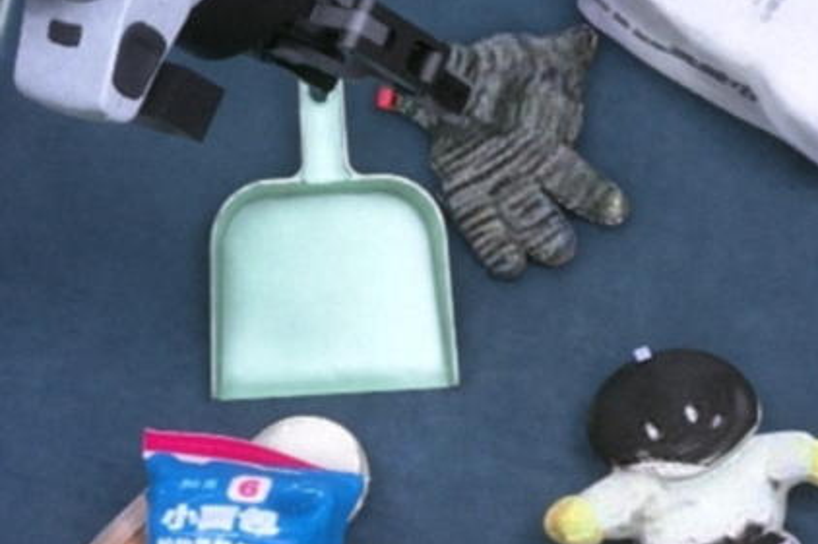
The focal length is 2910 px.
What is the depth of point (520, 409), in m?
1.69
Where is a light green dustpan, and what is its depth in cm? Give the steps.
Location: (316, 289)
Opposite edges: (318, 102), (335, 392)
Size in pixels = √((335 − 318)² + (392 − 102)²) = 290 px
Physical size ≈ 16.7 cm
Distance = focal length × physical size / size in pixels = 2910 × 16.7 / 290 = 167.6 cm
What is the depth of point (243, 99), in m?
1.70
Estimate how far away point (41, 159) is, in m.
1.67
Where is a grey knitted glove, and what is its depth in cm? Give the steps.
Location: (477, 161)
Opposite edges: (468, 44), (587, 218)
Size in pixels = √((587 − 468)² + (218 − 44)²) = 211 px
Physical size ≈ 12.5 cm
Distance = focal length × physical size / size in pixels = 2910 × 12.5 / 211 = 172.4 cm
